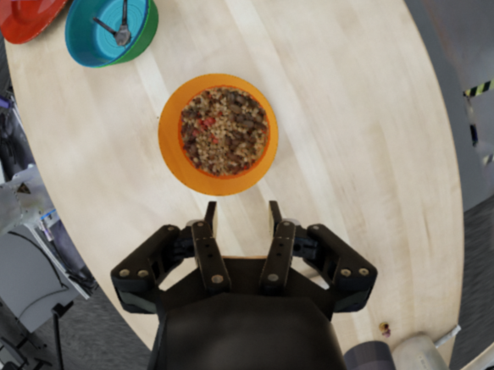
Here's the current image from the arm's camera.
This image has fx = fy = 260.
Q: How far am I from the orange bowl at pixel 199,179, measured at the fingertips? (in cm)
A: 8.3 cm.
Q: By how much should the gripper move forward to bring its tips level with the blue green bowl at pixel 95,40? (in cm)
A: 11.9 cm.
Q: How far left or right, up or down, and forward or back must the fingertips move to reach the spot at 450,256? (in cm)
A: Right: 31.0 cm; down: 11.2 cm; forward: 3.5 cm.
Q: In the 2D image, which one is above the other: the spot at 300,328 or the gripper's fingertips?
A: The gripper's fingertips.
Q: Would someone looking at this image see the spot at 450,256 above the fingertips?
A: No.
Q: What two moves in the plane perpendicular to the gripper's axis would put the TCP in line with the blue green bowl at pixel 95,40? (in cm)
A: Left: 19.2 cm; up: 17.4 cm.
